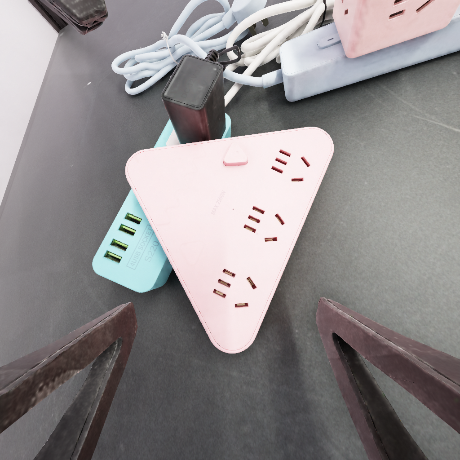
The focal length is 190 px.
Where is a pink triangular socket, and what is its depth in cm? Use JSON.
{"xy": [236, 239], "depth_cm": 11.5}
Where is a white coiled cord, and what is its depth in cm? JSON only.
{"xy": [255, 64], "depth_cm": 18.8}
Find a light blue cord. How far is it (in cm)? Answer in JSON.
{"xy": [252, 82], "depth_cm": 18.1}
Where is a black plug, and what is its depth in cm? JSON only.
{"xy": [201, 95], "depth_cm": 10.7}
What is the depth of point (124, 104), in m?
0.282
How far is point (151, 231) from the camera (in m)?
0.145
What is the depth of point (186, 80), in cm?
11.0
